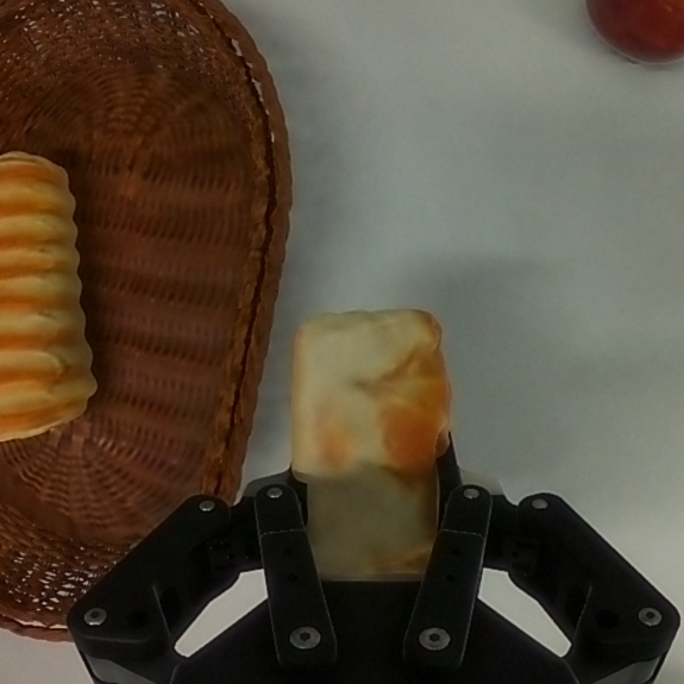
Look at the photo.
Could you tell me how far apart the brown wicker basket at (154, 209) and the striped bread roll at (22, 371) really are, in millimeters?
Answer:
111 millimeters
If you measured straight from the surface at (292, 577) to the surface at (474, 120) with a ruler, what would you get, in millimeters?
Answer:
262 millimeters
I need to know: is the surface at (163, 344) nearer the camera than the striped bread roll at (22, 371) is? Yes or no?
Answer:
No
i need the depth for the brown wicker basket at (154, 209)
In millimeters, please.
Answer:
308 millimeters
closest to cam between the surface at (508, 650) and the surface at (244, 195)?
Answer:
The surface at (508, 650)
